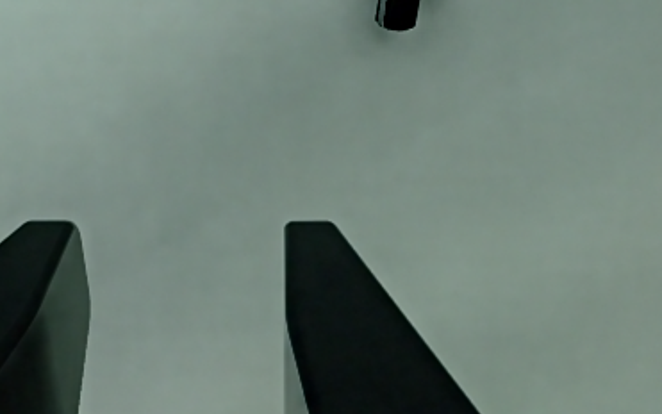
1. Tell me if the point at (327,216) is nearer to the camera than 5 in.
No
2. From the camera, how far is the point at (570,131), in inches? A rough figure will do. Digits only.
6
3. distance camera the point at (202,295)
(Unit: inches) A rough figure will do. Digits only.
7
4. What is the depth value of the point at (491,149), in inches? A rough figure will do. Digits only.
6
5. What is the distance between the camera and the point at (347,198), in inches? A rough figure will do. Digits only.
7
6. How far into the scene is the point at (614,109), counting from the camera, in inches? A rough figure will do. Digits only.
6
